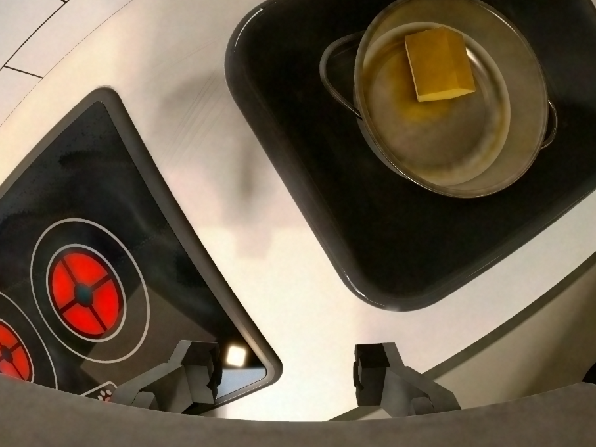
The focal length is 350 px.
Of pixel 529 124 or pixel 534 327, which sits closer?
pixel 529 124

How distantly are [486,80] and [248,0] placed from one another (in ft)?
0.557

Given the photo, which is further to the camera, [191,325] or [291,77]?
[291,77]

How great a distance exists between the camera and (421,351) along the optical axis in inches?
7.06

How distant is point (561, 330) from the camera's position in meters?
0.299

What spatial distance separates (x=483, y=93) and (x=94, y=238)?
10.56 inches

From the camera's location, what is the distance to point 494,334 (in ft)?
1.025

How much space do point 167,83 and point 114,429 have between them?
0.156 metres

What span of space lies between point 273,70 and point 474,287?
170 millimetres

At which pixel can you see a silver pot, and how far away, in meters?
[463, 127], 0.216 meters

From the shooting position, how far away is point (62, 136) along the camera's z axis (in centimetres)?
16.2

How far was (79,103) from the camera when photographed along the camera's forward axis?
159 millimetres

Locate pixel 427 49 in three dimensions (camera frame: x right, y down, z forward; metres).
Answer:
(0.076, -0.103, 0.178)

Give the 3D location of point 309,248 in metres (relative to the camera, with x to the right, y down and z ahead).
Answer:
(0.006, 0.013, 0.172)

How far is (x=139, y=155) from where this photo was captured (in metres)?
0.163

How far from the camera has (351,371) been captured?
182 mm

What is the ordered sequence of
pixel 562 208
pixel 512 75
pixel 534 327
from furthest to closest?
pixel 534 327 → pixel 512 75 → pixel 562 208

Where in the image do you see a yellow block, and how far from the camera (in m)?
[435, 62], 0.178 m

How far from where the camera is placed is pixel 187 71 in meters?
0.160
